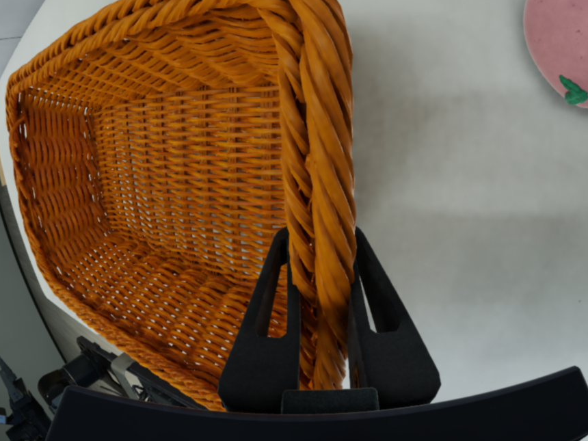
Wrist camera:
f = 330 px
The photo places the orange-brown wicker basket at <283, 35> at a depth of 6.7 cm.
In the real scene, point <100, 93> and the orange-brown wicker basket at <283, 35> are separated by 19.0 cm, point to point.
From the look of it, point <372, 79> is 16.3 cm from the camera.
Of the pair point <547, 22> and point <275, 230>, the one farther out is point <275, 230>.
